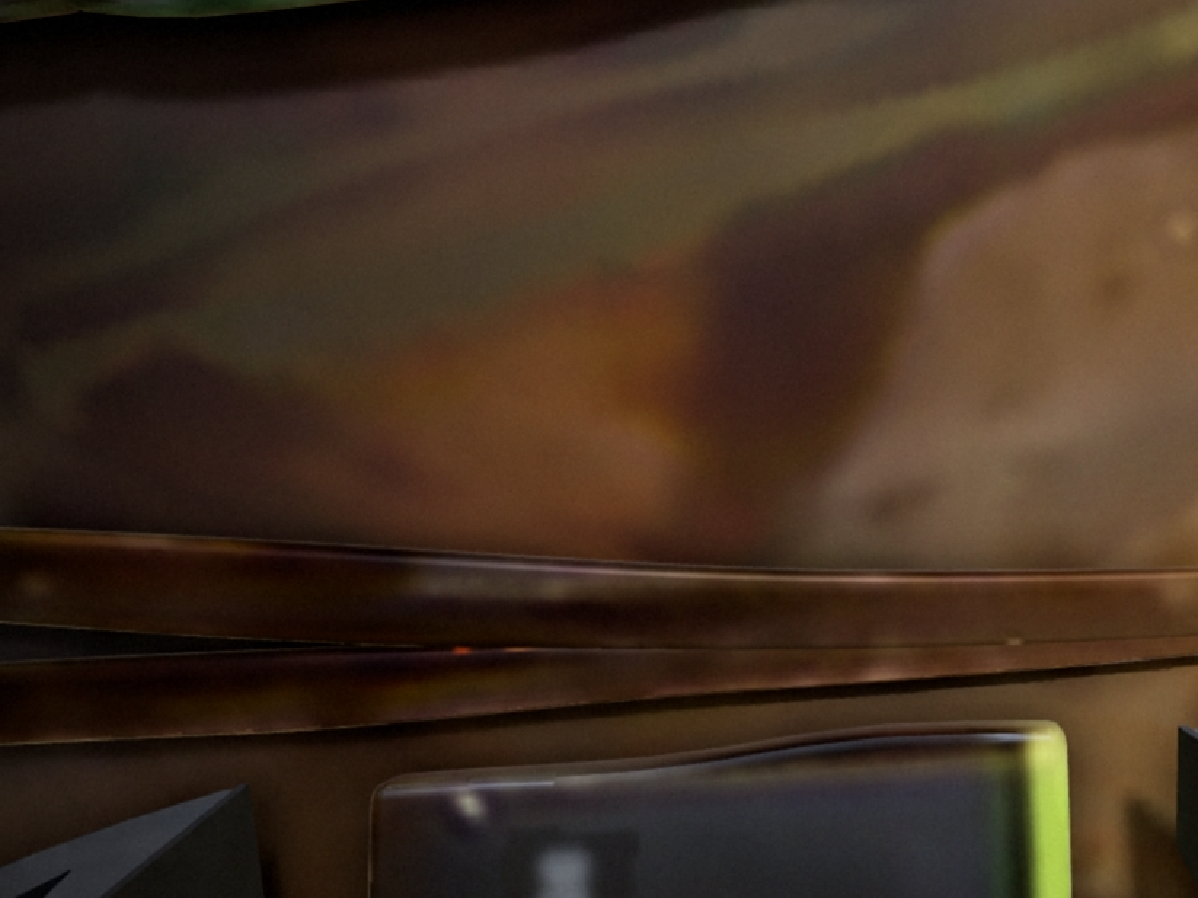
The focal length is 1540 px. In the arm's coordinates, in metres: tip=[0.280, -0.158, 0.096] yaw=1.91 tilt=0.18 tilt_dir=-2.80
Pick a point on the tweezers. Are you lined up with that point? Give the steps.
Tweezers: pixel (635, 625)
Spot straight below the gripper: (722, 874)
Offset right in the image ≈ -0.006 m
Offset up in the image ≈ 0.020 m
Image right, in the arm's axes = (cos(yaw), sin(yaw)) = (cos(1.91), sin(1.91)) = (-0.333, 0.943)
Image up, in the arm's axes = (-sin(yaw), cos(yaw)) = (-0.943, -0.333)
Move = offset right · image right + offset up · image up = -0.006 · (-0.333, 0.943) + 0.020 · (-0.943, -0.333) = (-0.017, -0.012) m
Goal = tip + move = (0.280, -0.158) + (-0.017, -0.012) = (0.263, -0.170) m
Length of the move = √((-0.017)² + (-0.012)²) = 0.021 m
Lined up (within 0.02 m)? 0.021 ≥ 0.02, so no
